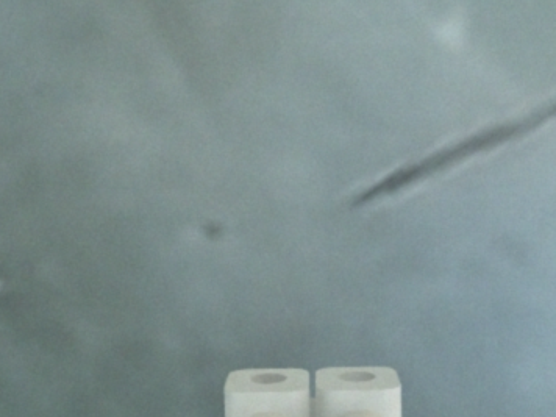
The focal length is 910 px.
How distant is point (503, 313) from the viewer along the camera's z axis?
6.10 inches

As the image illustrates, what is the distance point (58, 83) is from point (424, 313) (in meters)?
0.07

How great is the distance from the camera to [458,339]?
0.511 feet

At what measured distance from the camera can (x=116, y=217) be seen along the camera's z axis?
0.16 m

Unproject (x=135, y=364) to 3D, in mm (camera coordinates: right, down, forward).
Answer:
(-25, 27, 159)

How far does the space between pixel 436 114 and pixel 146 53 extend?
0.163 feet

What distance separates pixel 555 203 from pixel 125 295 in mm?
75

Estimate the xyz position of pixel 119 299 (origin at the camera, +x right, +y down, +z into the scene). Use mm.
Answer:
(-27, 16, 158)

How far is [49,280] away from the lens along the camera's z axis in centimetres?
15.9

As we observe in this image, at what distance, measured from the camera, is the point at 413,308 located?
0.16m

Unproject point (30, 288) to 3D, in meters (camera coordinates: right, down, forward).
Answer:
(-0.043, 0.014, 0.159)

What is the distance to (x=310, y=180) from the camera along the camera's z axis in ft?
0.51

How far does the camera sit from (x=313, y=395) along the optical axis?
15.8 cm

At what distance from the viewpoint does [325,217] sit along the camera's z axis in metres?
0.15

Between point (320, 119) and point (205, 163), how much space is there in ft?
0.07

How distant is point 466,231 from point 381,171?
18 millimetres

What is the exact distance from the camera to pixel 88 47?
0.508ft

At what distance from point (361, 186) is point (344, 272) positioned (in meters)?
0.01
